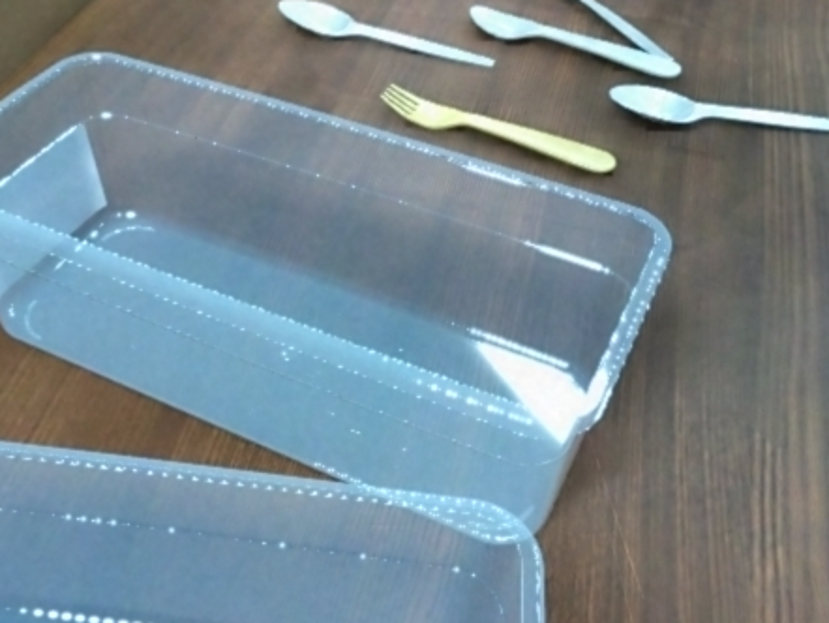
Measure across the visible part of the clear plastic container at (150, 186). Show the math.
Actual size ≈ 15.6 cm
Edges: (225, 431), (322, 112)
Size in pixels = √((322 - 225)² + (431 - 112)²) = 333 px
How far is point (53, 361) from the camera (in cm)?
46.6
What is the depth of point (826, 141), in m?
0.600
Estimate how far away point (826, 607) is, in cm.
37.3
